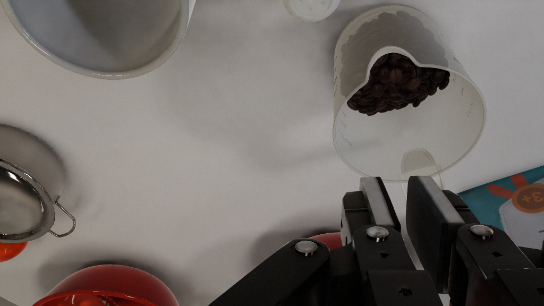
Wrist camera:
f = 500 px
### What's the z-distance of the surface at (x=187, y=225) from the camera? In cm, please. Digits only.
46.3

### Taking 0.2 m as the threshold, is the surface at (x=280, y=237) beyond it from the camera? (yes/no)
yes

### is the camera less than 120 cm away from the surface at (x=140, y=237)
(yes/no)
yes

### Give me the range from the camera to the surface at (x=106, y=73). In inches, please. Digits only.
9.4

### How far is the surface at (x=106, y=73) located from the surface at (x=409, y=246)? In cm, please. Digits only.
34.2

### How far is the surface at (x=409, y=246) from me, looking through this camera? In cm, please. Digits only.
47.6

